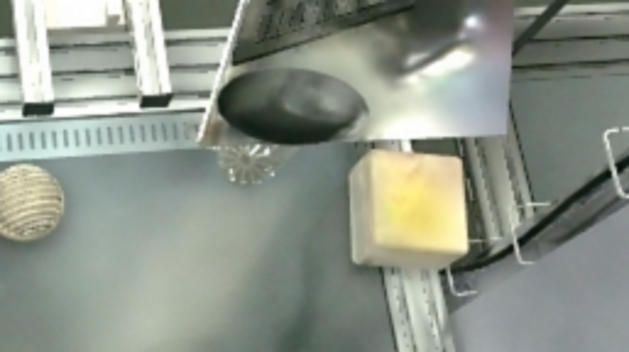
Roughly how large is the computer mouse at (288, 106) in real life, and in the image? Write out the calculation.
Real size ≈ 10.6 cm
Endpoints: (217, 106), (367, 106)
Apparent size = 367 - 217 = 150 px
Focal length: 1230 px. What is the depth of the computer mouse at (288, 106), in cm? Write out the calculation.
Depth = focal length * real size / apparent size = 1230 * 10.6 / 150 = 86.9 cm
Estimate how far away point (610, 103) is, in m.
1.356
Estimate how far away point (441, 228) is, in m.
1.184
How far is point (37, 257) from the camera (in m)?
1.161
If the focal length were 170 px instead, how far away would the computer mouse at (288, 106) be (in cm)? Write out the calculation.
Depth = focal length * real size / apparent size = 170 * 10.6 / 150 = 12.0 cm
